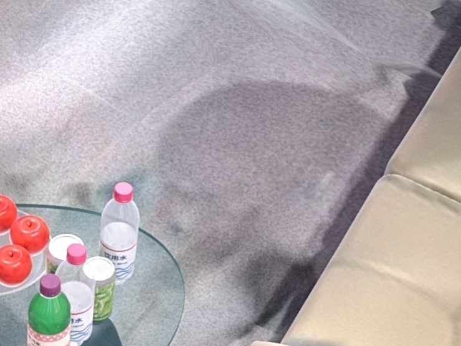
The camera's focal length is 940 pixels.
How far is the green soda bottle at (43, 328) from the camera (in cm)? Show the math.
Actual size ≈ 6.3 cm
Opposite edges: (27, 328), (70, 328)
Apparent size = 70 − 27 = 43 px
Distance from the camera = focal length × actual size ÷ apparent size = 940 × 6.3 ÷ 43 = 137.7 cm
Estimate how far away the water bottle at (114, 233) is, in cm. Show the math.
Actual size ≈ 6.2 cm
Opposite edges: (100, 232), (137, 235)
Apparent size = √((137 − 100)² + (235 − 232)²) = 37 px
Distance from the camera = focal length × actual size ÷ apparent size = 940 × 6.2 ÷ 37 = 157.5 cm
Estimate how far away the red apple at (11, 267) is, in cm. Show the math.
Actual size ≈ 7.2 cm
Opposite edges: (11, 244), (11, 286)
Apparent size = 286 − 244 = 42 px
Distance from the camera = focal length × actual size ÷ apparent size = 940 × 7.2 ÷ 42 = 161.1 cm
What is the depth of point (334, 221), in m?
2.434
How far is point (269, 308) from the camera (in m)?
2.199
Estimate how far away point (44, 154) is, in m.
2.403
